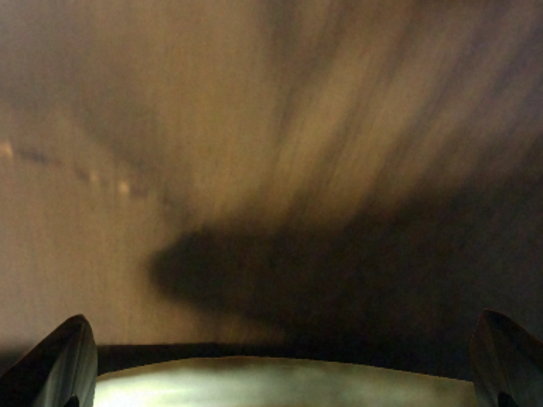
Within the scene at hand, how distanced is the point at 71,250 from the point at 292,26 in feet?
0.223

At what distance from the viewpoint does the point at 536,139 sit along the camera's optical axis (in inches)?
3.53

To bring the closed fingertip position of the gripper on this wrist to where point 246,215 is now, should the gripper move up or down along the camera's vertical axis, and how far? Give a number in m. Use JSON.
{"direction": "up", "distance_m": 0.025}

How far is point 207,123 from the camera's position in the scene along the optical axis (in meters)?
0.086

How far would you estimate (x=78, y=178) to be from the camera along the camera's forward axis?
94mm

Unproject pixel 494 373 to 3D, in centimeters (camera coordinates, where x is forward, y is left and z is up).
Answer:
(9.2, -4.1, -3.1)

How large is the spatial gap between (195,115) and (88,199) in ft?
0.099

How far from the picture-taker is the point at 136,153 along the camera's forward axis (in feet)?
0.296

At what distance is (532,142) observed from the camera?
3.55 inches

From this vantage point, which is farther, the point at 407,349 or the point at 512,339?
the point at 407,349

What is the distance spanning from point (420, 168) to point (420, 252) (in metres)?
0.024

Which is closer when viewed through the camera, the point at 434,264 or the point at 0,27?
the point at 0,27

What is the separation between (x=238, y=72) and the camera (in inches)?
3.14

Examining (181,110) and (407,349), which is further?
(407,349)

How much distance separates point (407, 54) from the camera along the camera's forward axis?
3.08 inches

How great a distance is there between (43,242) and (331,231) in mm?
62

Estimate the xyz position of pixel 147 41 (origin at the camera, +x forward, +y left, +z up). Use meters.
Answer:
(0.076, 0.019, 0.025)

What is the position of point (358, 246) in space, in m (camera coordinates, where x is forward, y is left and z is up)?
(0.108, -0.019, -0.009)

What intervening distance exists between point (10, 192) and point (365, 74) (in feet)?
0.231

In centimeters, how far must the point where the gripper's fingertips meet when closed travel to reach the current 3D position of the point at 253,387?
2.9

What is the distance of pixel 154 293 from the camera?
0.118 meters

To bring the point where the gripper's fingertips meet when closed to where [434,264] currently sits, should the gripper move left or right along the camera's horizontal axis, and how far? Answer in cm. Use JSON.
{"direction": "right", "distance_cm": 3.5}

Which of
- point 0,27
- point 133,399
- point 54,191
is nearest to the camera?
point 0,27

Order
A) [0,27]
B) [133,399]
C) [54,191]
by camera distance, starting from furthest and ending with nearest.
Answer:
[133,399]
[54,191]
[0,27]

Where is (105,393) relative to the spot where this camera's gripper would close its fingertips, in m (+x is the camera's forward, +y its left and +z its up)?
(0.019, 0.042, -0.019)

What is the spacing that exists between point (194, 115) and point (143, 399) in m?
0.076

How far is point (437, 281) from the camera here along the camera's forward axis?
0.117 m
